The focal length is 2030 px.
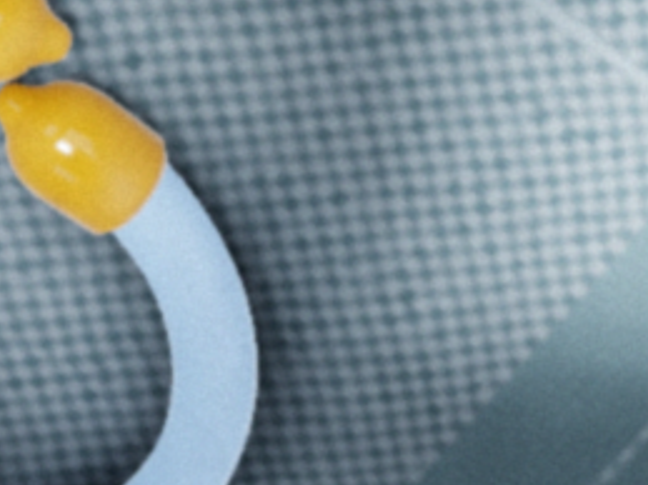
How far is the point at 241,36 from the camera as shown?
0.503ft

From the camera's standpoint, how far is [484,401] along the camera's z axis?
0.169 m

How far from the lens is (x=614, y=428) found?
17.1cm

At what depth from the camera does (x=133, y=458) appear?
0.170 meters

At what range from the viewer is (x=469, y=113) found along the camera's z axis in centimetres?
15.7

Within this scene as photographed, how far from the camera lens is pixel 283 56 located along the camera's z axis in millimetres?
154

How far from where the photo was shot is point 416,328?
0.543 ft

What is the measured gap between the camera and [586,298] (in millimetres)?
165
